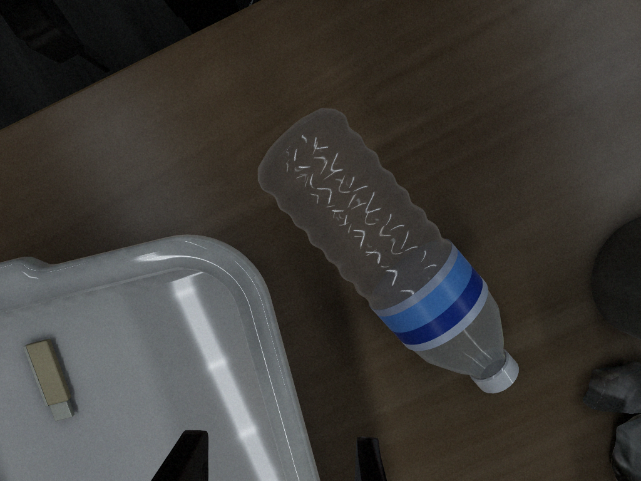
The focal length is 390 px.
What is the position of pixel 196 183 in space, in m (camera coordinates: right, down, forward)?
(-0.081, -0.037, 0.254)

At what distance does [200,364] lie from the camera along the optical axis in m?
0.268

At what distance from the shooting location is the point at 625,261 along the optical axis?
0.247 meters

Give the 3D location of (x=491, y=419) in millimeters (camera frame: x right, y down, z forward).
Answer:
(125, 131, 285)

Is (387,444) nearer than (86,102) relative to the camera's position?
No

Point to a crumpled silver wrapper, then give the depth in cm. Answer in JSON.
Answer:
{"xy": [603, 389], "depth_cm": 27.2}

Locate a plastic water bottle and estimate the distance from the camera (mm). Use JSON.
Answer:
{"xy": [346, 187], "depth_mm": 197}

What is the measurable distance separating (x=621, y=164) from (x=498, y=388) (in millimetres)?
173

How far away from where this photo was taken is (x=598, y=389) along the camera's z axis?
0.902 ft

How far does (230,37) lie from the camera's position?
0.243 meters

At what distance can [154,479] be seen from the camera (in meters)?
0.098

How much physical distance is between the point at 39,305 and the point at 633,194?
16.00 inches

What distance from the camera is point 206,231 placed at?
0.259 meters

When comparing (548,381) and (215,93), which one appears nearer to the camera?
(215,93)

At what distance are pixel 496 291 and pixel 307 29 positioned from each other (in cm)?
21.5

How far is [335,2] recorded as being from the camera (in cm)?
24.3

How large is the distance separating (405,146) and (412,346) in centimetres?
12.7

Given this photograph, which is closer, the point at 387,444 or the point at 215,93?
the point at 215,93

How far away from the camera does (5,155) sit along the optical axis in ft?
0.811

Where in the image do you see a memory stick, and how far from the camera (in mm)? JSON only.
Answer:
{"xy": [54, 389], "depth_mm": 260}
